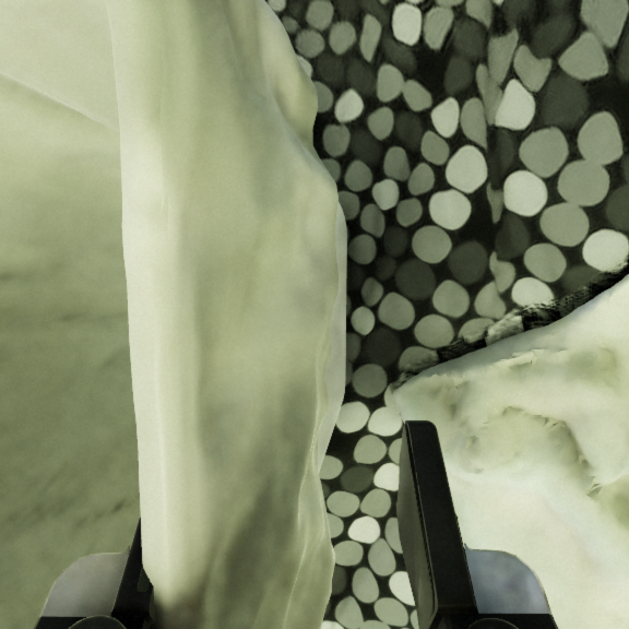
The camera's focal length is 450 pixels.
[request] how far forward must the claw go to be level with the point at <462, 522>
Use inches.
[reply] 3.6 in
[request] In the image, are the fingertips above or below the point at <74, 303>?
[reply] below
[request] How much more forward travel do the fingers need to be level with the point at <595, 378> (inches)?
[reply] 5.0 in
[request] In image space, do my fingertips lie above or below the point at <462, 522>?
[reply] above
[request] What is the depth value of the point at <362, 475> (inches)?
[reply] 15.4 in
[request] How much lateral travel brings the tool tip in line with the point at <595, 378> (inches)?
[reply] right: 7.1 in
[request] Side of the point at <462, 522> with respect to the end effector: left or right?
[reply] right
